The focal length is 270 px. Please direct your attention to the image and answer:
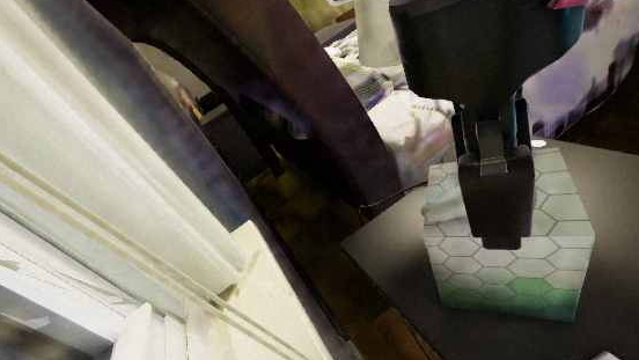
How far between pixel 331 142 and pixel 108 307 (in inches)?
17.42

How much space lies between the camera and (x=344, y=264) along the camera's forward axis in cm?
125.8

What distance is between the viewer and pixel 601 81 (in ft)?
2.89

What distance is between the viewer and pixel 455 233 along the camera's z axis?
248mm

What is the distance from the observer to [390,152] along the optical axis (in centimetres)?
73.5

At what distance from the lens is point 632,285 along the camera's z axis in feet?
0.92

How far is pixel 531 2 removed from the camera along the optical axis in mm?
117

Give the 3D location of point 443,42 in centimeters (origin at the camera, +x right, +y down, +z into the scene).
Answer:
(5.2, -5.9, 13.1)

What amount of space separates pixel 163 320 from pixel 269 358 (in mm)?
79

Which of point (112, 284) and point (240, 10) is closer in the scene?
point (112, 284)

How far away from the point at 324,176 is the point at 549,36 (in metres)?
1.20

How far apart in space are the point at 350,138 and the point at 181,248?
1.340ft

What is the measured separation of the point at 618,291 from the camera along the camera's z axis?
11.05 inches

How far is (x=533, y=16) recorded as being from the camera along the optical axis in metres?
0.12

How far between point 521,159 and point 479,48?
5.0 cm

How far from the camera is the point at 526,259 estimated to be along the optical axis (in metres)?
0.24

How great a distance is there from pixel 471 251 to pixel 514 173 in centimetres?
15.2

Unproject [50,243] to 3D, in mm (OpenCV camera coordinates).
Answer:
(-150, 36, 132)

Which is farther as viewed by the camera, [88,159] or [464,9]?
[88,159]

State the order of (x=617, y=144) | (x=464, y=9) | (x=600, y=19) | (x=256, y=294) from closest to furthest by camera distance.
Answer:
(x=464, y=9) < (x=256, y=294) < (x=600, y=19) < (x=617, y=144)

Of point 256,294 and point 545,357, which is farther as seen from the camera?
point 545,357

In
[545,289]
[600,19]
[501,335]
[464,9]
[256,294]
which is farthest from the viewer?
[600,19]

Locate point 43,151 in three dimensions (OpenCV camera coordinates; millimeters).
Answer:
(-155, -15, 138)
